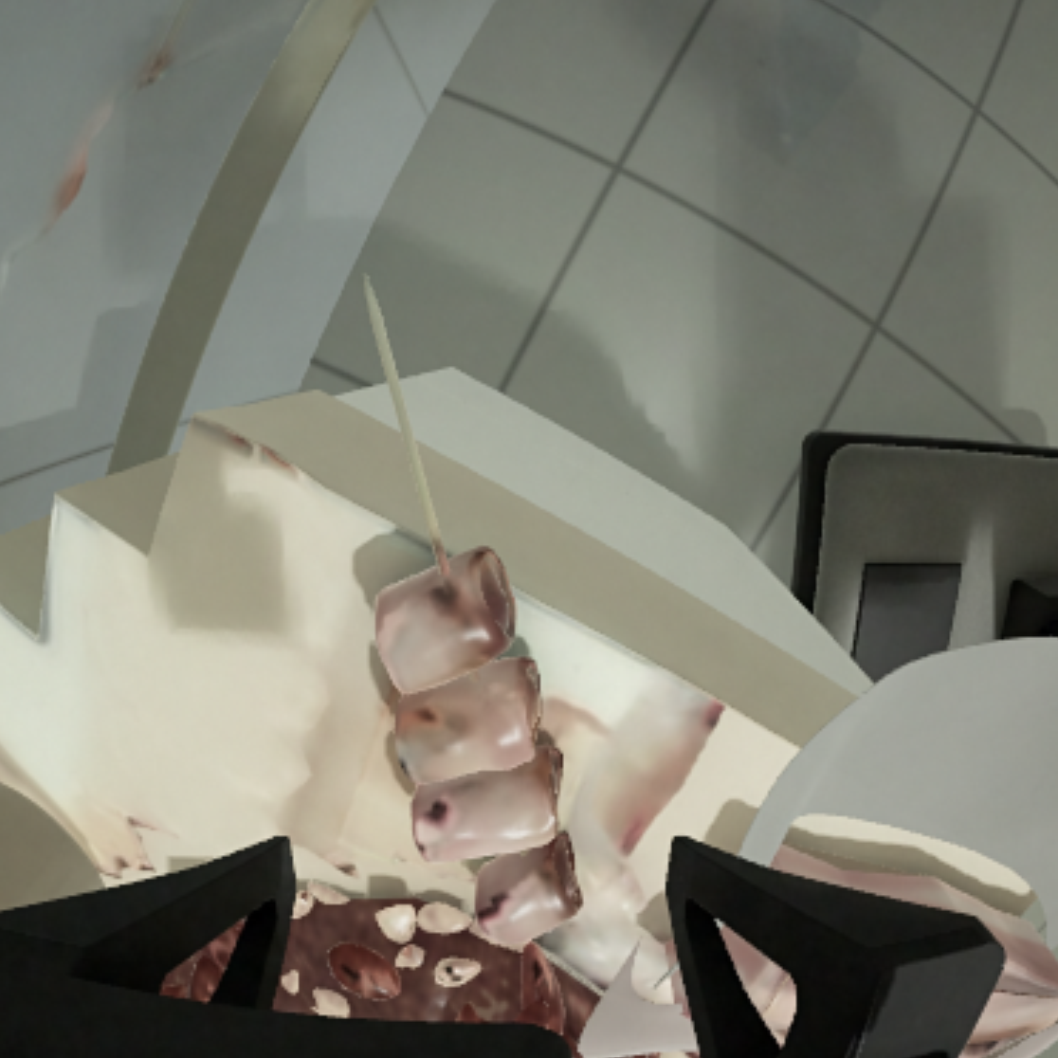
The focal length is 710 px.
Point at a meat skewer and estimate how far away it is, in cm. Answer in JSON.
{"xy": [450, 723], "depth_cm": 22.0}
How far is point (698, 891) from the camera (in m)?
0.117
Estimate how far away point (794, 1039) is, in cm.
7.5
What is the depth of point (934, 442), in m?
0.819
